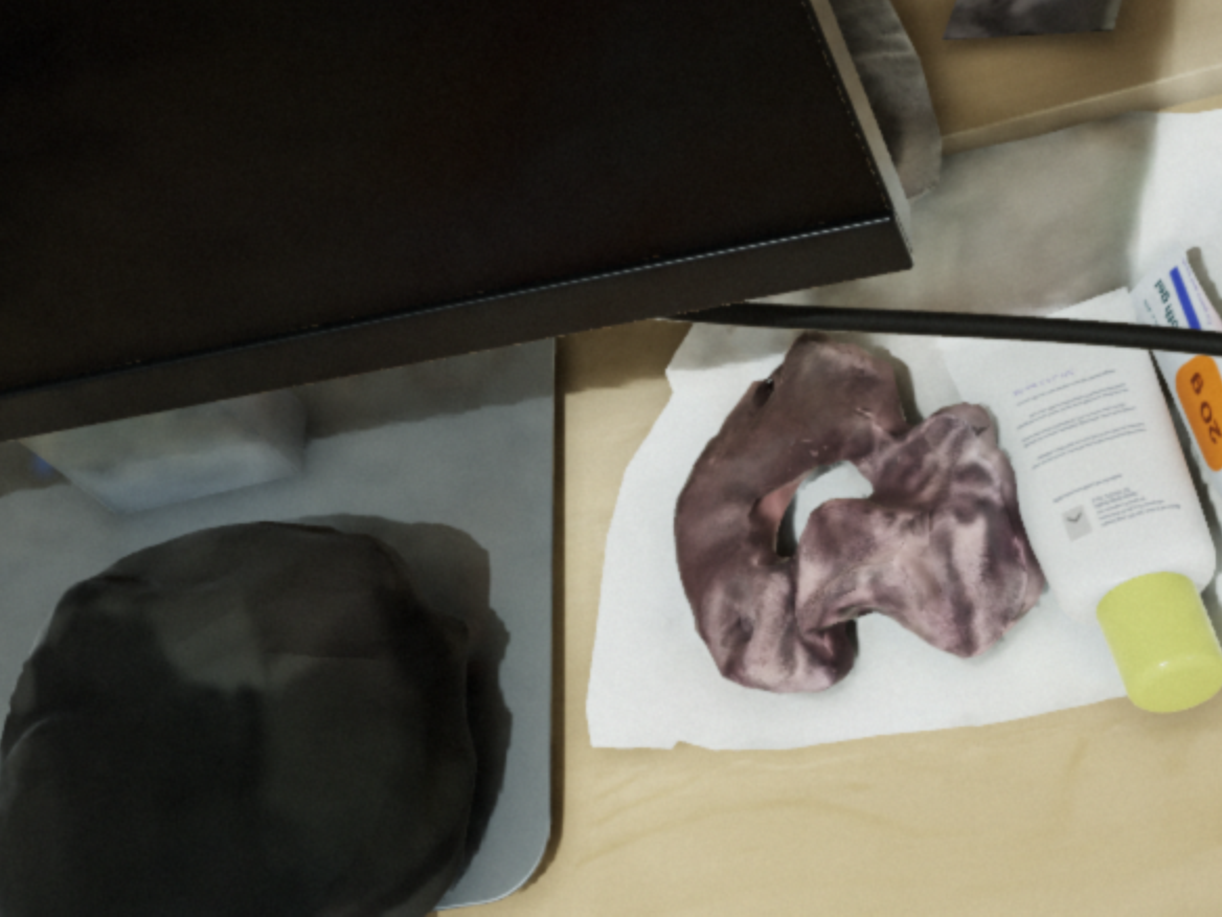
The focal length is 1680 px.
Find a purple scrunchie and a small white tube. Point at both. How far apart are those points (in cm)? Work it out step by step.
Purple scrunchie: at (881, 549), depth ≈ 42.6 cm
Small white tube: at (1204, 390), depth ≈ 43.0 cm
Difference across the image ≈ 9.2 cm
Depth difference = 43.0 - 42.6 = 0.4 cm
Distance = √(difference across the image² + depth difference²) = √(9.2² + 0.4²) = 9.2 cm
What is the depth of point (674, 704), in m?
0.452
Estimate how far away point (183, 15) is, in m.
0.265
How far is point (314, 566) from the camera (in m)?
0.448
